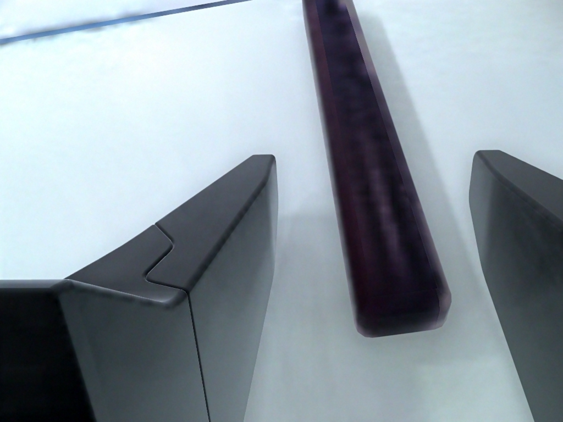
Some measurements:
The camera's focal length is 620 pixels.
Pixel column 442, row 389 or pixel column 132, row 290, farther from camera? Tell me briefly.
My answer is pixel column 442, row 389.
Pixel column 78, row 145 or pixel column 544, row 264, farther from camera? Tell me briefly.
My answer is pixel column 78, row 145.
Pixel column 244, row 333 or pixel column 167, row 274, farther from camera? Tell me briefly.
My answer is pixel column 244, row 333.
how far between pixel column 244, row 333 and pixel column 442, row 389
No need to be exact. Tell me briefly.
approx 3 cm
